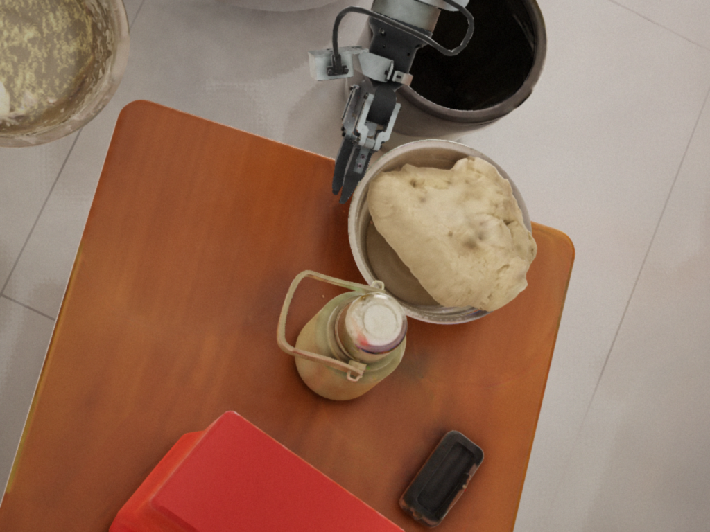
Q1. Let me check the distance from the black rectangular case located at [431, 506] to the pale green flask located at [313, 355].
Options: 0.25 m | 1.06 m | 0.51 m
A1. 0.25 m

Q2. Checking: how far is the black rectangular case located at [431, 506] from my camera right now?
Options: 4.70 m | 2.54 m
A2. 2.54 m

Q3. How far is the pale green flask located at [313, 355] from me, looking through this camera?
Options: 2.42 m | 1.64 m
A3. 2.42 m

